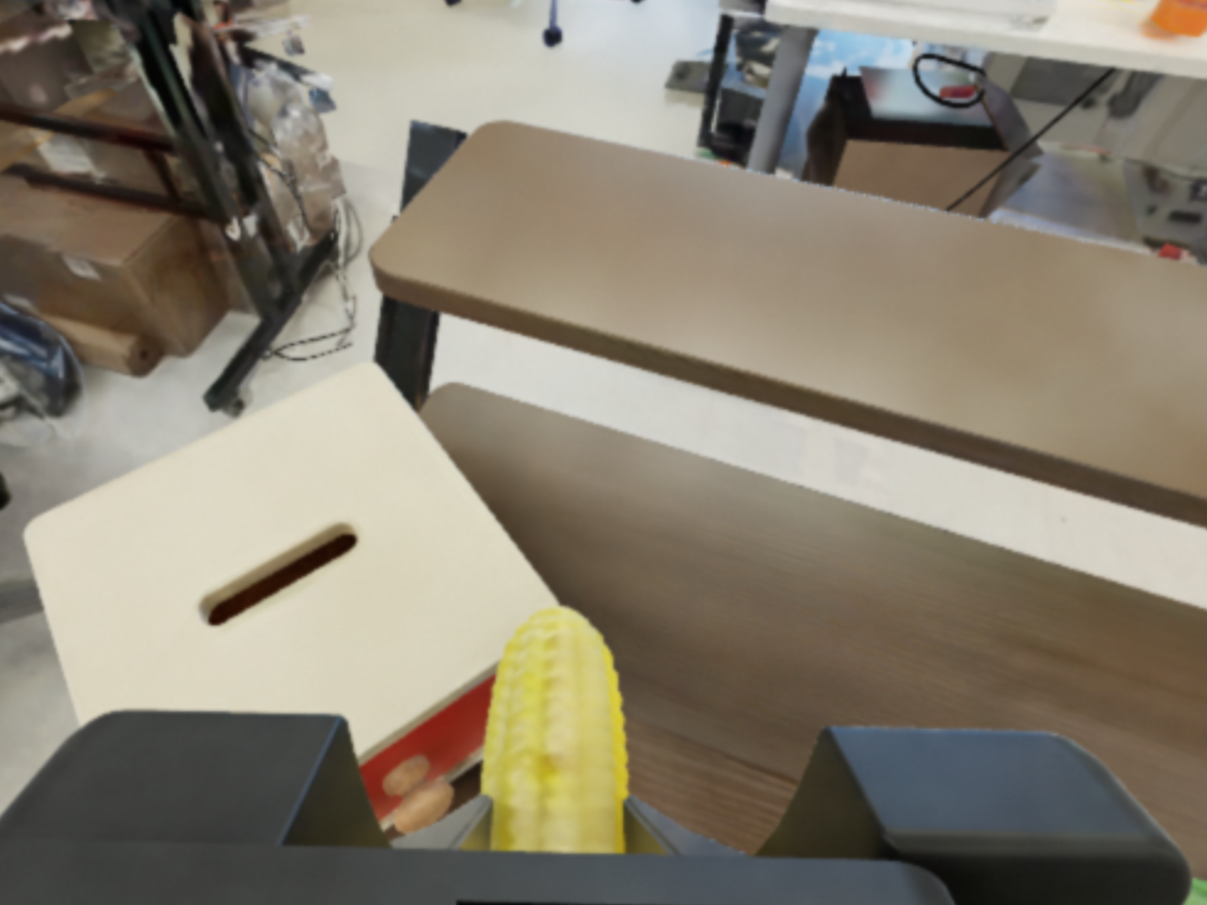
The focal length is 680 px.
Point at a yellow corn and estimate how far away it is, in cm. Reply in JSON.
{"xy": [558, 803], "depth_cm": 13.4}
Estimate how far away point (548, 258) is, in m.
0.321
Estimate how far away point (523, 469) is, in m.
0.407
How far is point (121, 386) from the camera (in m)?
1.362
